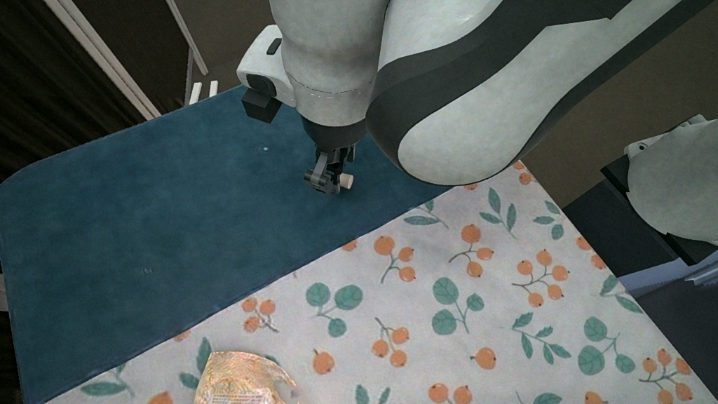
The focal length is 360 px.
Question: Tell me the distance from the camera to the spot at pixel <441, 64>. (Unit: millimeters) Format: JSON
Answer: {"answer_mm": 162}

Question: Looking at this photo, what's the depth of the spot at pixel <584, 219>? (Unit: millimeters) Format: JSON
Answer: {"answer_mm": 604}

Question: Is the spot at pixel <411, 284> further back in the scene than the spot at pixel <320, 22>? Format: JSON
Answer: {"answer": true}

Question: Need to know if the spot at pixel <348, 70> is further from the camera than the spot at pixel <261, 320>. Format: JSON
Answer: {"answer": false}

Question: What's the distance between the spot at pixel <152, 373> and the spot at pixel <411, 284>? (Unit: millimeters) Format: JSON
Answer: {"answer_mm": 327}

Question: distance from camera to the spot at pixel <152, 373>? (Unit: millimeters) Format: JSON
Answer: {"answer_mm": 417}

Question: distance between the spot at pixel <584, 219> and the spot at pixel <348, 70>? (Unit: millimeters) Format: JSON
Answer: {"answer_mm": 530}

